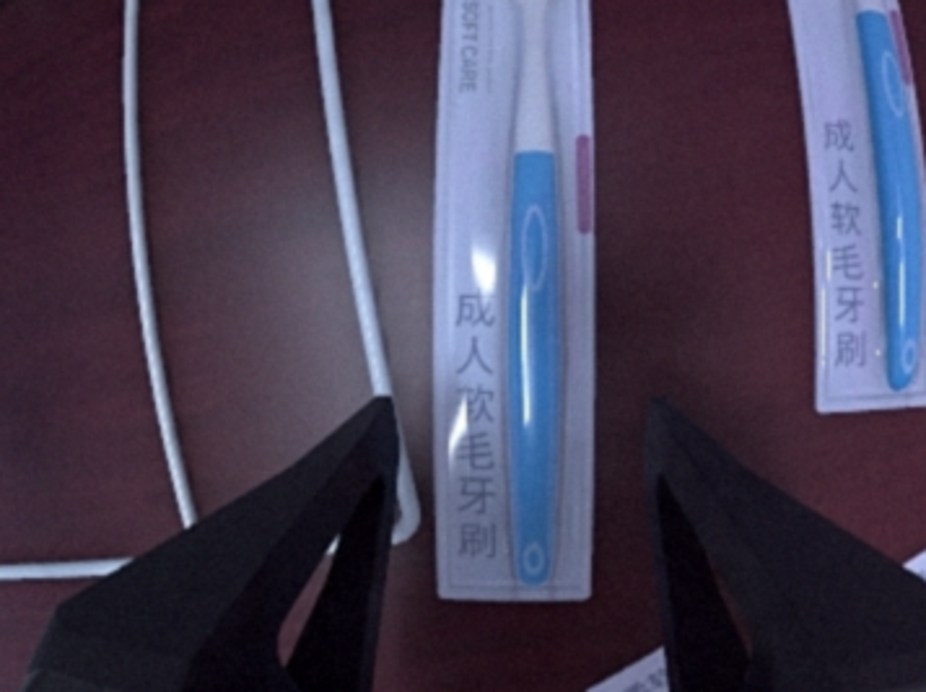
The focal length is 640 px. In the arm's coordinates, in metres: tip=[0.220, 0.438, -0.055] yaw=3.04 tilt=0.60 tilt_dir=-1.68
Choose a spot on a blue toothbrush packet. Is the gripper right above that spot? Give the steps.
Blue toothbrush packet: pixel (512, 14)
Where the gripper would land: (522, 405)
Gap right in the image ≈ -0.002 m
Gap up in the image ≈ 0.101 m
Image right, in the arm's axes = (cos(yaw), sin(yaw)) = (cos(3.04), sin(3.04)) = (-0.995, 0.101)
Image up, in the arm's axes = (-sin(yaw), cos(yaw)) = (-0.101, -0.995)
Move = gap right × image right + gap up × image up = -0.002 × (-0.995, 0.101) + 0.101 × (-0.101, -0.995) = (-0.008, -0.101) m
Goal = tip + move = (0.220, 0.438) + (-0.008, -0.101) = (0.212, 0.337) m
Length of the move = √((-0.008)² + (-0.101)²) = 0.101 m
Lined up (within 0.02 m)? 0.101 ≥ 0.02, so no
